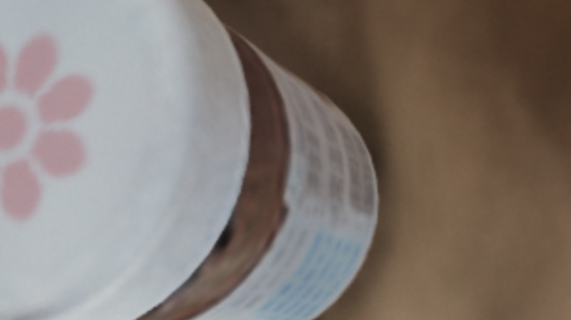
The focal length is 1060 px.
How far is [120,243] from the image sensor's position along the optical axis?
0.593 feet

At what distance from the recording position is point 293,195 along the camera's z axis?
0.217m

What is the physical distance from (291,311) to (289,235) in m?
0.034

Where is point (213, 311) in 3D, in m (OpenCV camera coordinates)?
(-0.015, 0.031, 0.219)

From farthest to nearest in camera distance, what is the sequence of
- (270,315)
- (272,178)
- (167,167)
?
(270,315), (272,178), (167,167)

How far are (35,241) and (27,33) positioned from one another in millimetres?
40

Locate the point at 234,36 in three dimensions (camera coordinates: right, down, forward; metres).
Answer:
(-0.011, -0.025, 0.220)

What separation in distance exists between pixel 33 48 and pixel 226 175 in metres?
0.045

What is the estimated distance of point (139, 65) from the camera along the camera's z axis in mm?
188

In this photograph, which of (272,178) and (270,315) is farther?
(270,315)

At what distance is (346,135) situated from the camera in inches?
10.03

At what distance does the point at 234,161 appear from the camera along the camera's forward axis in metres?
0.189

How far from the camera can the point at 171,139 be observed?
0.595ft

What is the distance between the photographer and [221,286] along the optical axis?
21.1 centimetres

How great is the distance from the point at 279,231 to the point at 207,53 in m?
0.047

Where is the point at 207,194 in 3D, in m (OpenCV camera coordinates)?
(-0.013, 0.006, 0.184)

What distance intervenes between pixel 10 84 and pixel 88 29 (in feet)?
0.064

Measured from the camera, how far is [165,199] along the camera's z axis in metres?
0.179

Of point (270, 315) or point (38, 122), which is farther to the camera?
point (270, 315)

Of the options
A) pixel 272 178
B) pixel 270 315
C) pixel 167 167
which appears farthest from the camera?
pixel 270 315

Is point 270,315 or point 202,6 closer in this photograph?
point 202,6

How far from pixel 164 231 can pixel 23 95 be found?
0.043 m

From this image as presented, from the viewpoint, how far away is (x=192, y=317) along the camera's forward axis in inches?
8.51
